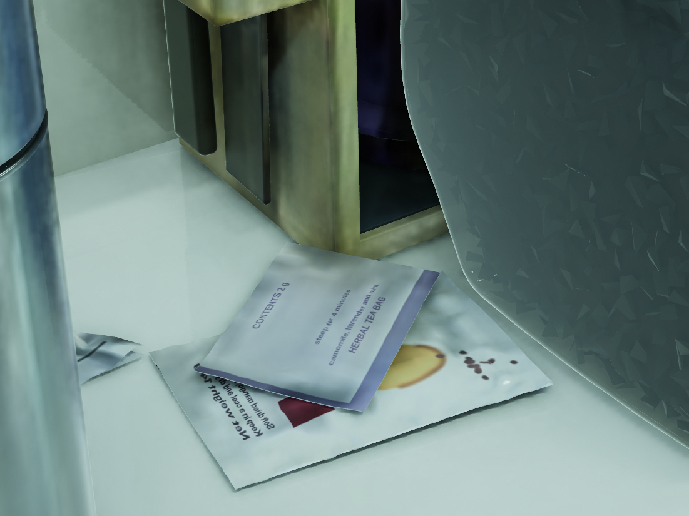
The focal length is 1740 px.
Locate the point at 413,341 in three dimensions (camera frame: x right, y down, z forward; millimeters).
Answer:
(23, 28, 576)

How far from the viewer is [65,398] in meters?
0.403

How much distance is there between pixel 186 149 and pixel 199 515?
219 mm

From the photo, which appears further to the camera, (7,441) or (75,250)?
(75,250)

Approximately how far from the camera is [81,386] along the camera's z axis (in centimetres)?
57.0

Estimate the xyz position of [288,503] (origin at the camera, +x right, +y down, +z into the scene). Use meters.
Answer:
(-0.017, 0.073, 0.520)

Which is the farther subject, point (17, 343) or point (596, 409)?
point (596, 409)

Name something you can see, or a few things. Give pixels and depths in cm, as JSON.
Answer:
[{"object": "dark grey slab", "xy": [237, 109], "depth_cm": 61.9}]

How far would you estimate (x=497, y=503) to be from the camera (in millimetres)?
518

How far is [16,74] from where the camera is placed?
35.4cm

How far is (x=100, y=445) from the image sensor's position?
21.45 inches

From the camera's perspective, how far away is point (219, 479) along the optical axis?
0.530 meters

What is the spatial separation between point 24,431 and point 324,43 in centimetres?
22.0

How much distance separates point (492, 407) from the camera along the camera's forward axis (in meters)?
0.557

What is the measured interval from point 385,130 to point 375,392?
121 millimetres

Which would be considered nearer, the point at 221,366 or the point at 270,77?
the point at 221,366

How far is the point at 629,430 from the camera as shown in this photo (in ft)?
1.790

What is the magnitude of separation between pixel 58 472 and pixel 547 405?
0.654 feet
